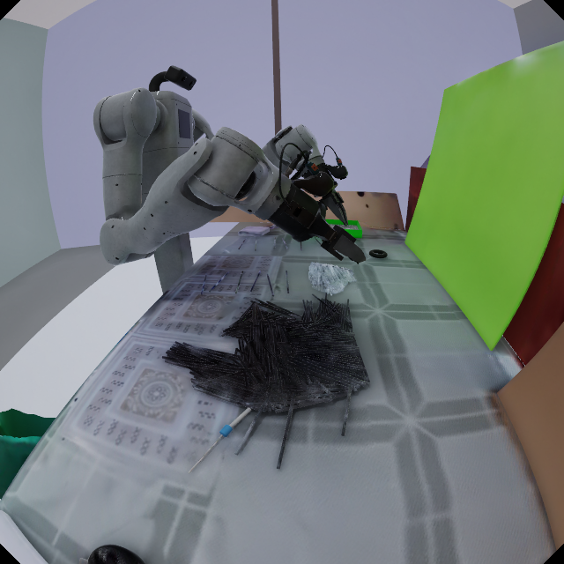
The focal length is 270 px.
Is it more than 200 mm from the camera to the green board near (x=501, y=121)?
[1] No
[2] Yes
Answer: [2] Yes
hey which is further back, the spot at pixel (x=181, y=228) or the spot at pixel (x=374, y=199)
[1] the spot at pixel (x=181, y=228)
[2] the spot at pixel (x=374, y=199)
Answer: [2] the spot at pixel (x=374, y=199)
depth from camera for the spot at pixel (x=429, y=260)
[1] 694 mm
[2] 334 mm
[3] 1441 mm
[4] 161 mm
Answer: [1] 694 mm
